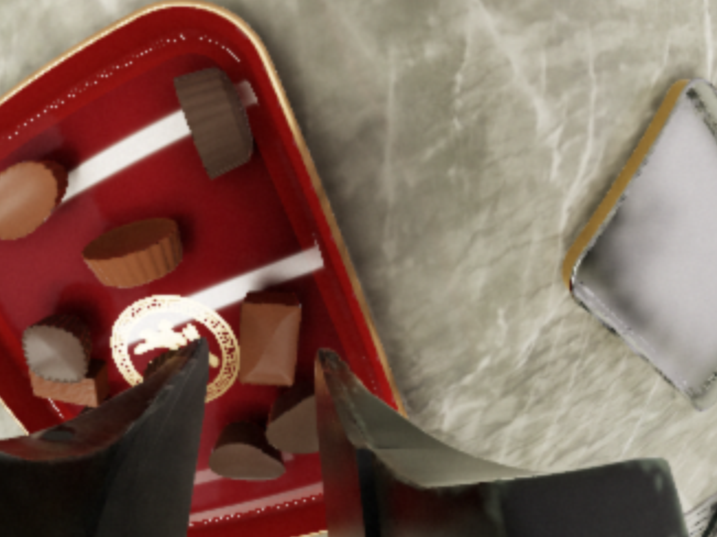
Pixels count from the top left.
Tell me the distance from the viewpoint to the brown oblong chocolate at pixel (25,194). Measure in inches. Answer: 5.4 inches
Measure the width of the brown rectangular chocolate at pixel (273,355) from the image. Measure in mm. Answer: 22 millimetres
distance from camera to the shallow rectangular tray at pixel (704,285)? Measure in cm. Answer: 18.1 centimetres
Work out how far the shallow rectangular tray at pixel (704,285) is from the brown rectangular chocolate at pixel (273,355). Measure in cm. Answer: 23.7 centimetres
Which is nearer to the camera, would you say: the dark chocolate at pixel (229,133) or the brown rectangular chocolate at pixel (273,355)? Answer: the dark chocolate
